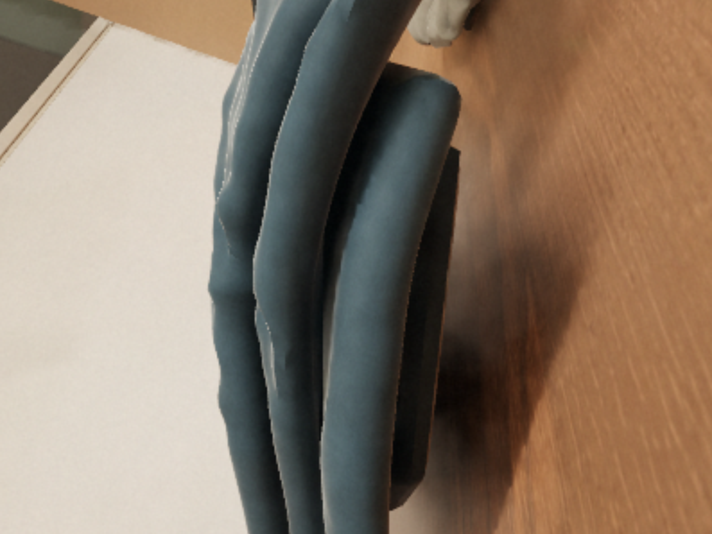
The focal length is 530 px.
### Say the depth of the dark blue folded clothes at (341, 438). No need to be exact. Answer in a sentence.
The dark blue folded clothes at (341, 438) appear at a camera distance of 0.14m.

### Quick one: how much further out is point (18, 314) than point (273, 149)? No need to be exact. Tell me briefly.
Along the viewing axis, point (18, 314) lies beyond point (273, 149) by 0.41m.

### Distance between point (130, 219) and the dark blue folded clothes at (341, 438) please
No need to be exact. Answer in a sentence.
The estimated distance from the dark blue folded clothes at (341, 438) to point (130, 219) is 0.56m.

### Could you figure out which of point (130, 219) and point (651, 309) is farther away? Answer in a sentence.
Between point (130, 219) and point (651, 309), the more distant from the lens is point (130, 219).

